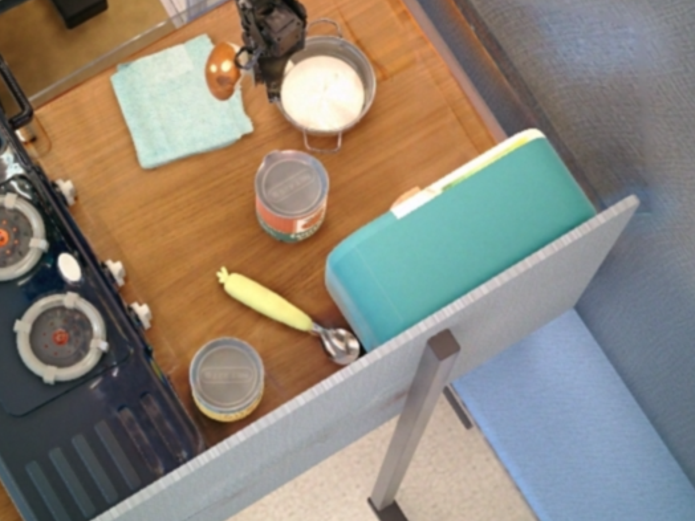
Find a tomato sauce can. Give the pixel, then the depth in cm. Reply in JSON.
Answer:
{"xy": [300, 174], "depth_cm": 177.3}

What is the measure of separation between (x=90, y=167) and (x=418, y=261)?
1.188 feet

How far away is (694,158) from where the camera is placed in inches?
71.80

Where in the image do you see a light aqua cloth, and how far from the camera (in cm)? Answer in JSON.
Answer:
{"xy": [153, 86], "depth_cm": 186.2}

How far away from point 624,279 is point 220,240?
0.41 m

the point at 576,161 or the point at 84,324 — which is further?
the point at 576,161

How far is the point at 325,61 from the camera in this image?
6.176 ft

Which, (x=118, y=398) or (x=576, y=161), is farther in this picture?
(x=576, y=161)

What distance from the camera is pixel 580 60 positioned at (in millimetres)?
1866

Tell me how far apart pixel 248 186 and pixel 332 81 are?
13.3 centimetres

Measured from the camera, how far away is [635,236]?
6.149 ft

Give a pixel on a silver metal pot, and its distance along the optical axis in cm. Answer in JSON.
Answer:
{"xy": [311, 106], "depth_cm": 187.0}

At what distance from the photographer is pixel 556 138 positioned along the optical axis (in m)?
1.92

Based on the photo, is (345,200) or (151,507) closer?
(151,507)

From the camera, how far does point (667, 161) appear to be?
6.019 ft

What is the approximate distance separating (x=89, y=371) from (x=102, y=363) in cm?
1.4

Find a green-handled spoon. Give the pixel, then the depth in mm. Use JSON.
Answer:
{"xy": [263, 297], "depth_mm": 1802}

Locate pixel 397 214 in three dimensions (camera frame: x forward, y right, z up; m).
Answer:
(1.684, 0.043, 0.040)

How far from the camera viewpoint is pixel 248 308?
1.82 metres

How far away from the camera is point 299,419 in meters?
1.59

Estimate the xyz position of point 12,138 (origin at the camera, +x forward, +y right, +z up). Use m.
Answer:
(1.806, -0.312, 0.114)
